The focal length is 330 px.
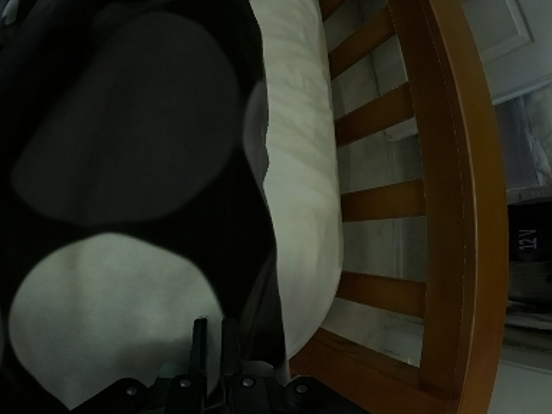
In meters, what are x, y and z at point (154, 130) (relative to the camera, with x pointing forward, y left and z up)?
(0.145, 0.057, 0.036)

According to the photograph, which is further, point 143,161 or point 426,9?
point 426,9

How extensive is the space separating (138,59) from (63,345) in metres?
0.153

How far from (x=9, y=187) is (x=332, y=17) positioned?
5.230 ft

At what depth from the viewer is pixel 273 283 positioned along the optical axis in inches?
7.16

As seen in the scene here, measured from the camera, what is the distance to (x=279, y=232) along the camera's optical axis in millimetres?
324

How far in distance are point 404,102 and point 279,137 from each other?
138 mm

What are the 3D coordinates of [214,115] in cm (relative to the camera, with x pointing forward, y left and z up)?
(15.4, 2.9, 4.5)

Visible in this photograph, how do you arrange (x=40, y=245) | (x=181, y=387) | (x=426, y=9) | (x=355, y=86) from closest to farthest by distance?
(x=181, y=387) < (x=40, y=245) < (x=426, y=9) < (x=355, y=86)

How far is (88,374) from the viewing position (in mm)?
131

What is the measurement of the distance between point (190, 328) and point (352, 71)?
1.465 m

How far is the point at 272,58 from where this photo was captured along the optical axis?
13.17 inches

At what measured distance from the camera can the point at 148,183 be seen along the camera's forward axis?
140 millimetres

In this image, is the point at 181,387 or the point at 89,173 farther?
the point at 89,173

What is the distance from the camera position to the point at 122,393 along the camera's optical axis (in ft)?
0.297

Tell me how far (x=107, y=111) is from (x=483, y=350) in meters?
0.316

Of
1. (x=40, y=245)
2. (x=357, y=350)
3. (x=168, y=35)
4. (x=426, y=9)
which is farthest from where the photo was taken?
(x=357, y=350)

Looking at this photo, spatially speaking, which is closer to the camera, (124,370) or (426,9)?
(124,370)

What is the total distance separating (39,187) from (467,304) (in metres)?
0.287

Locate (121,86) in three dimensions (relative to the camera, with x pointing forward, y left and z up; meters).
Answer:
(0.142, 0.075, 0.060)

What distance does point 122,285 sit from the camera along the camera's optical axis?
0.453 feet

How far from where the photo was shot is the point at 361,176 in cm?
134.9

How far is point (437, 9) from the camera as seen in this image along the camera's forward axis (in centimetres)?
23.1
